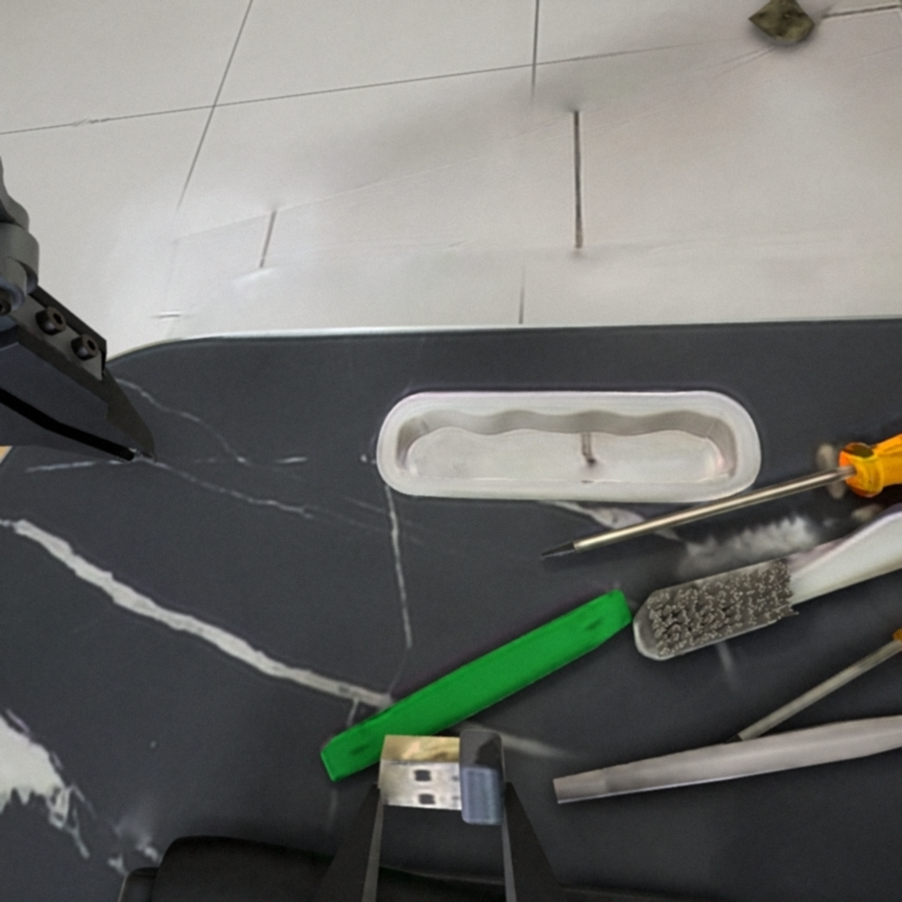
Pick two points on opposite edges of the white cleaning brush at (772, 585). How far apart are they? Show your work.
Real span ~ 1.4 cm
Opposite edges: (764, 562), (783, 616)
Apparent span = sqrt((783 - 764)**2 + (616 - 562)**2) = 57 px
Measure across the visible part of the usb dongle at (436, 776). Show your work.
Real span ~ 2.1 cm
Opposite edges: (378, 776), (504, 776)
Apparent span = 504 - 378 = 126 px
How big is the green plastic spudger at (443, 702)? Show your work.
Real span ~ 9.0 cm
Opposite edges: (325, 765), (627, 606)
Apparent span = sqrt((627 - 325)**2 + (765 - 606)**2) = 341 px
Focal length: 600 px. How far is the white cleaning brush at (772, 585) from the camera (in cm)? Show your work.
Depth = focal length * real span / apparent span = 600 * 1.4 / 57 = 14.7 cm
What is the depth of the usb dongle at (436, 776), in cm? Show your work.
Depth = focal length * real span / apparent span = 600 * 2.1 / 126 = 10.0 cm
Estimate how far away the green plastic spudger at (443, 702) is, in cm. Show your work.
Depth = focal length * real span / apparent span = 600 * 9.0 / 341 = 15.8 cm
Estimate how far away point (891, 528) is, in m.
0.151
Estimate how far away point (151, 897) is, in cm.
12.5
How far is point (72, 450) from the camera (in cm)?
15.8
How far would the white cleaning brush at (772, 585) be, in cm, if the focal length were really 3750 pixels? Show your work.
Depth = focal length * real span / apparent span = 3750 * 1.4 / 57 = 92.1 cm
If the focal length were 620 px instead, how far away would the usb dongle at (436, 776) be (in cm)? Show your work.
Depth = focal length * real span / apparent span = 620 * 2.1 / 126 = 10.3 cm
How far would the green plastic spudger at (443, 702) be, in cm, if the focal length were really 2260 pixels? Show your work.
Depth = focal length * real span / apparent span = 2260 * 9.0 / 341 = 59.6 cm
